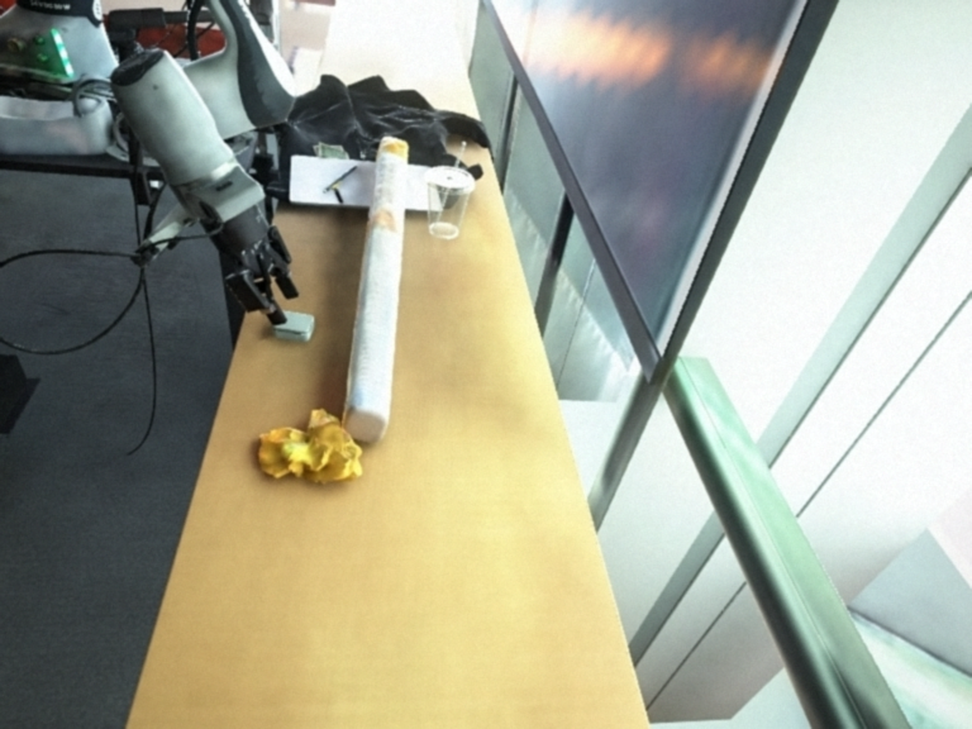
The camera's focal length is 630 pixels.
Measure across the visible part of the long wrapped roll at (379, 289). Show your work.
Real span ≈ 5.8 cm
Edge pixels: (359, 287), (398, 292)
Apparent span = √((398 − 359)² + (292 − 287)²) = 39 px
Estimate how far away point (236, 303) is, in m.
1.569
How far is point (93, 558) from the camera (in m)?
1.353
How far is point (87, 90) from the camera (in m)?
1.151
